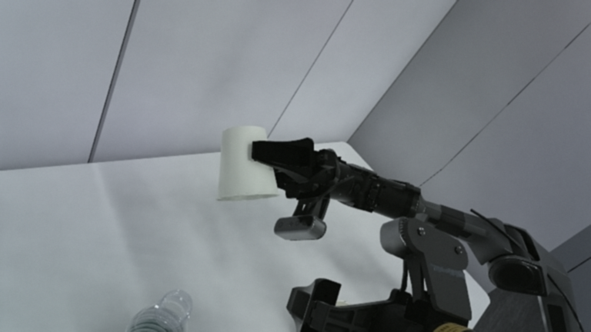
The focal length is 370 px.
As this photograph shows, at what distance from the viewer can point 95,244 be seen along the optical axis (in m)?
0.525

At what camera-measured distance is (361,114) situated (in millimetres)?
1178

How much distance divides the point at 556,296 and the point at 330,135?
730mm

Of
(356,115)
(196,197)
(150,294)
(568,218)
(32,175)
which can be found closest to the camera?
(150,294)

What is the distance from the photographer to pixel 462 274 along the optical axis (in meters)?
0.291

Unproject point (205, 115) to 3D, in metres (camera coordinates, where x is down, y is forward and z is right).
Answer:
(-0.101, 0.738, -0.180)

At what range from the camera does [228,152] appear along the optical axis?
0.420 meters

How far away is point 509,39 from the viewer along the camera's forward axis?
36.34 inches

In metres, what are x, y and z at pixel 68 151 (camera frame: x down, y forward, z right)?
(-0.024, 0.601, -0.371)

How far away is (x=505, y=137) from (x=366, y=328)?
2.749 ft

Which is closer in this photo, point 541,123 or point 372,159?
point 541,123

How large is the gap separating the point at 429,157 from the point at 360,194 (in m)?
0.597

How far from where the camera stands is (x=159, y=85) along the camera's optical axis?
614mm

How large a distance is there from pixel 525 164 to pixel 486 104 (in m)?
0.182

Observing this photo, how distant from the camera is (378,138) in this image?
119.4 centimetres

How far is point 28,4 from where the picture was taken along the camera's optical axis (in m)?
0.417

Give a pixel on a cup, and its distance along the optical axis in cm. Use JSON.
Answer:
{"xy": [237, 148], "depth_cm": 41.6}

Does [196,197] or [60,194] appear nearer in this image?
[60,194]
